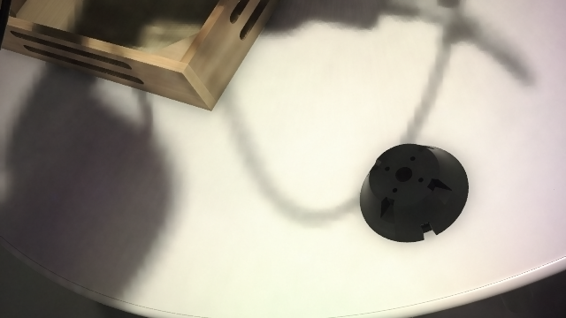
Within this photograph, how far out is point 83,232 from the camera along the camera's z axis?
678mm

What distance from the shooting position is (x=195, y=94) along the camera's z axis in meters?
0.681

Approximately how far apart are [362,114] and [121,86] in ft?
0.736

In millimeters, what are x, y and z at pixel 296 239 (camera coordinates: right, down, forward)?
(9, 55, 604)

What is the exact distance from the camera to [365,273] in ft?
1.875

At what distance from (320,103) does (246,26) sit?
104 millimetres

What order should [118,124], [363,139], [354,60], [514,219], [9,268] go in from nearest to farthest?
[514,219] < [363,139] < [354,60] < [118,124] < [9,268]

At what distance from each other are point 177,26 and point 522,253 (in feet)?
1.197

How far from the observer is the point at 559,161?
22.15 inches

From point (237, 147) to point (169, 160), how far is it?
58 mm

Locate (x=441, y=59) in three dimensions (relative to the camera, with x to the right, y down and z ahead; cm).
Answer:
(11.5, -7.2, 63.9)

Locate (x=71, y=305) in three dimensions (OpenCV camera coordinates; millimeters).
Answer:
(-411, 284, 1714)

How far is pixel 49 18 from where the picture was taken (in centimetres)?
83.0

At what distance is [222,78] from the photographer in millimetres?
696

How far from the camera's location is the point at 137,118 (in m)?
0.721

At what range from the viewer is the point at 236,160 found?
0.660 meters

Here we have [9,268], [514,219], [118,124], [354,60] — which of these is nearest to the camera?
[514,219]

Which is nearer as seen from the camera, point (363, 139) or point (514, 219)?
point (514, 219)

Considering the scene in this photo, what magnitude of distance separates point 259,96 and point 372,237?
0.532 ft

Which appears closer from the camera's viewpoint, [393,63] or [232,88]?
[393,63]

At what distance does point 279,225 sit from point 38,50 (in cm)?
31.7

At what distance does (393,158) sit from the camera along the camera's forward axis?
580 mm

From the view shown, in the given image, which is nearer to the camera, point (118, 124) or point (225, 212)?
point (225, 212)
